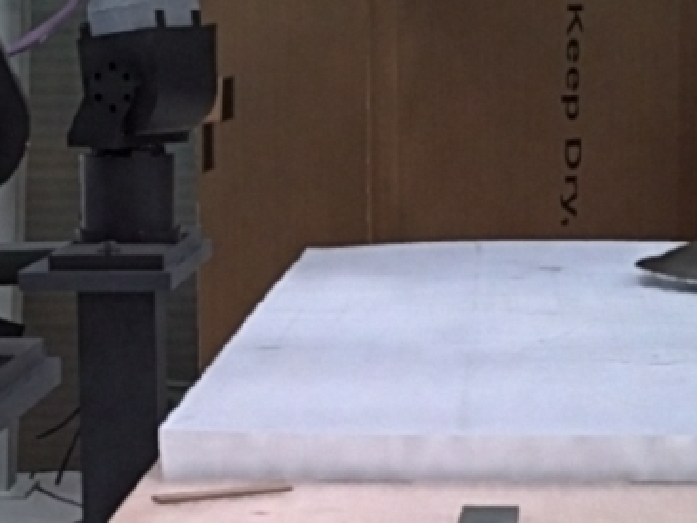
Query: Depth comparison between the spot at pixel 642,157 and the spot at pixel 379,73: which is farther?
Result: spot at pixel 642,157
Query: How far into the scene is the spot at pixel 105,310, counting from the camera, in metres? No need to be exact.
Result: 1.6
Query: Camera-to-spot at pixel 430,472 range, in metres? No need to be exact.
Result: 0.9
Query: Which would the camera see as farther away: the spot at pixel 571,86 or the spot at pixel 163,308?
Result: spot at pixel 571,86
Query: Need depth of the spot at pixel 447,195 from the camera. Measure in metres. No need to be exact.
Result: 2.6
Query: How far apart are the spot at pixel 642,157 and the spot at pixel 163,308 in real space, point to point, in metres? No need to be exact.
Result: 1.4
